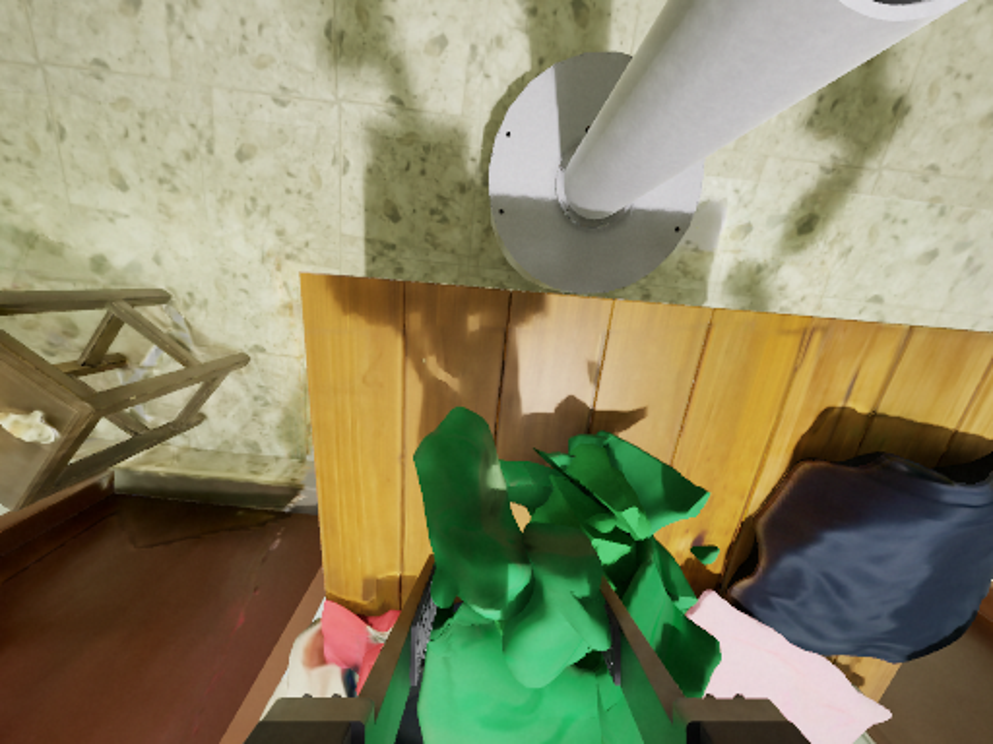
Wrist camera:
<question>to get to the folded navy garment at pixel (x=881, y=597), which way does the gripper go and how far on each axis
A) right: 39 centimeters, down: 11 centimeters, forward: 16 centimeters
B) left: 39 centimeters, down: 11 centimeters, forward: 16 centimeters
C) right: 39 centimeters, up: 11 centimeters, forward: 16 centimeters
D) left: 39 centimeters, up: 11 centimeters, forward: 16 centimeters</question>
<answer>A</answer>
